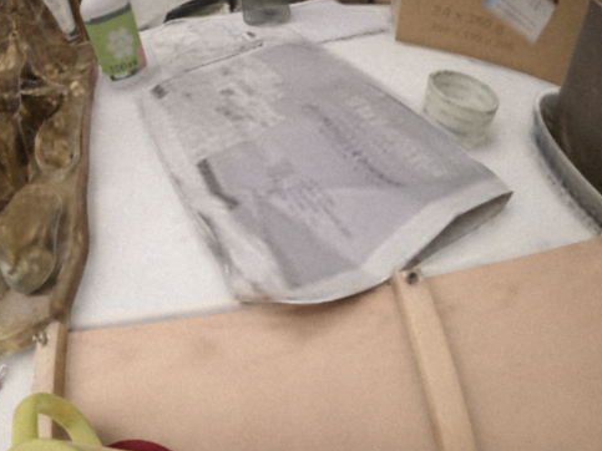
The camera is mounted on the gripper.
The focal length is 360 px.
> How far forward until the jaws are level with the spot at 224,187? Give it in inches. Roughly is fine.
Around 9 inches
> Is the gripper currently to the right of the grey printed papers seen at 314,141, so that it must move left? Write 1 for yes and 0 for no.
0
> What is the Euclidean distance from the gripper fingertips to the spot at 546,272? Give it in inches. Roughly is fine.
Around 12 inches
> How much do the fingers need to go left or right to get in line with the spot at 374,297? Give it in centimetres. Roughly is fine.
10 centimetres to the right
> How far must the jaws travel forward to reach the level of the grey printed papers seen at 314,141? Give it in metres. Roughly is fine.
Around 0.25 metres
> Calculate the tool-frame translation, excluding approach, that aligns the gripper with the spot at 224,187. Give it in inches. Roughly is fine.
1 inch to the left, then 4 inches up
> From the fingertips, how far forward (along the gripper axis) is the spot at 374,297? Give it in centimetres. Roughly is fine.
Around 15 centimetres
